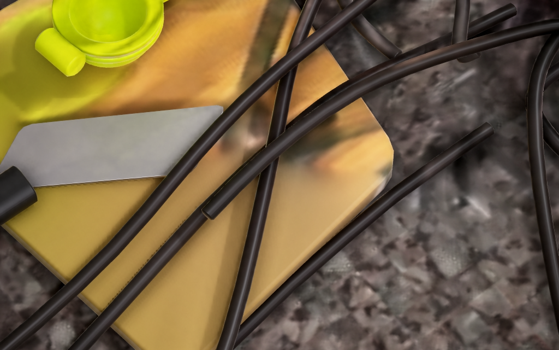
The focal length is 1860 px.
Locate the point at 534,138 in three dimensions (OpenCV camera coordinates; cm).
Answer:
(10.2, -1.5, 74.3)

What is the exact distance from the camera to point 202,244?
763mm

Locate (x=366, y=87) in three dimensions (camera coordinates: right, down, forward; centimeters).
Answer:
(3.5, -3.5, 75.1)

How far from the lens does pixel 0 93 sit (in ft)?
2.61

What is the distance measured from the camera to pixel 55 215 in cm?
77.0

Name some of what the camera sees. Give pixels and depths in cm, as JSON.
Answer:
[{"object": "stove grate", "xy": [423, 57], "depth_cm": 75.4}]

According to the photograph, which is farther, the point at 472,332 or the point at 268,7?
the point at 268,7

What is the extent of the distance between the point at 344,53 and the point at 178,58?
0.241 feet

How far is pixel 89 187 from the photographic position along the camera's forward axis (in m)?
0.78

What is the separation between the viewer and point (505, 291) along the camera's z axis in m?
0.77

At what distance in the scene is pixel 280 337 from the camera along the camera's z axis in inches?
29.88

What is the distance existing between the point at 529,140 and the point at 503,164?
1.89 inches

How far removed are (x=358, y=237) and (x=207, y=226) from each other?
0.06 meters

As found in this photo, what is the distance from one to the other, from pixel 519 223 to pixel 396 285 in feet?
0.19

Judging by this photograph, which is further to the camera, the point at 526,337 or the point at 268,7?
the point at 268,7

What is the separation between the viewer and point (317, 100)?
2.546ft

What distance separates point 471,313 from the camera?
762 millimetres
